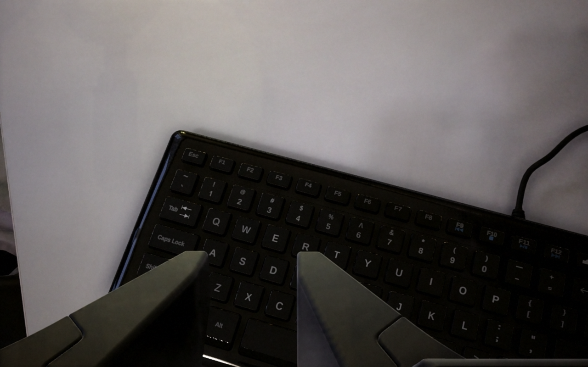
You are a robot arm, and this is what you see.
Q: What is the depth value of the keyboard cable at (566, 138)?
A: About 40.1 centimeters.
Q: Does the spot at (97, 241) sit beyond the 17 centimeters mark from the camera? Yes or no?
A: Yes.
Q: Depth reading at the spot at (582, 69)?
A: About 44.7 centimeters.
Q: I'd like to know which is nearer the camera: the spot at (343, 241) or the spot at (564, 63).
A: The spot at (343, 241).
